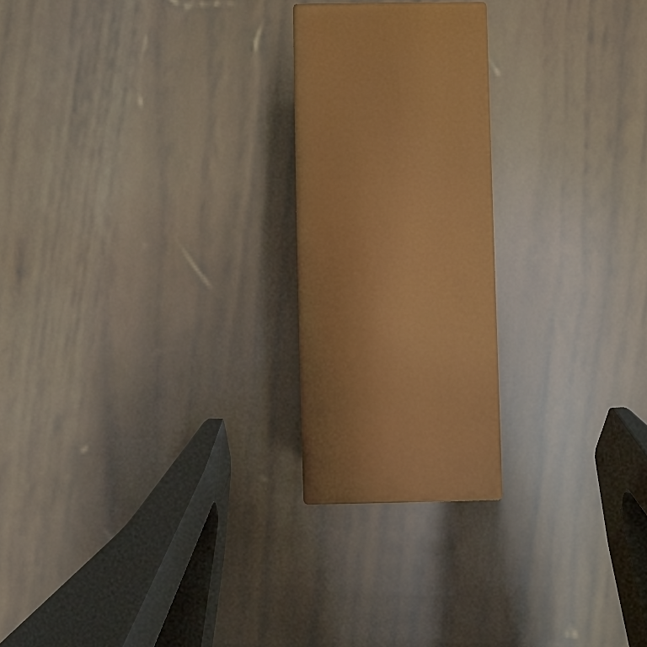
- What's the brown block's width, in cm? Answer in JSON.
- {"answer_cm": 3.8}
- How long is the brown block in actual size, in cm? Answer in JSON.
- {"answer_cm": 9.8}
